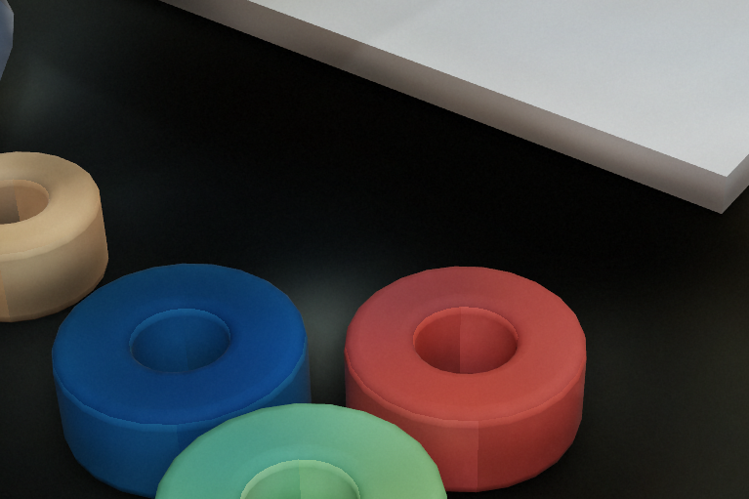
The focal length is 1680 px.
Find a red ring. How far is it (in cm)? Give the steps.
Location: (519, 356)
Endpoints: (344, 379), (584, 379)
Size in the image = 584 - 344 = 240 px
Real size ≈ 3.4 cm
Depth = focal length × real size / size in the image = 1680 × 3.4 / 240 = 23.8 cm
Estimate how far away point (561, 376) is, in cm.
23.4
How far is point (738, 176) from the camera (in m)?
0.29
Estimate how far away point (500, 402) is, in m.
0.23
